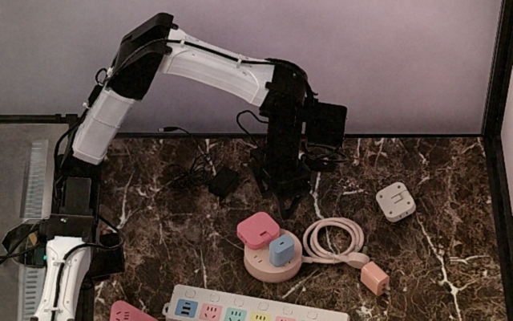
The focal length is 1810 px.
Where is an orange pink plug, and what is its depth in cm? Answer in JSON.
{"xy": [381, 282], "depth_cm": 306.8}
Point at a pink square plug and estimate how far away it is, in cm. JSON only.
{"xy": [266, 233], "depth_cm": 312.9}
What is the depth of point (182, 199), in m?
3.23
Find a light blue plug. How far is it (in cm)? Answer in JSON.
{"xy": [280, 245], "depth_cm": 307.6}
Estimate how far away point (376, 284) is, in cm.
307.0
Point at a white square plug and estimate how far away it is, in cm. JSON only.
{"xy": [394, 208], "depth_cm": 320.0}
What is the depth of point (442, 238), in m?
3.18
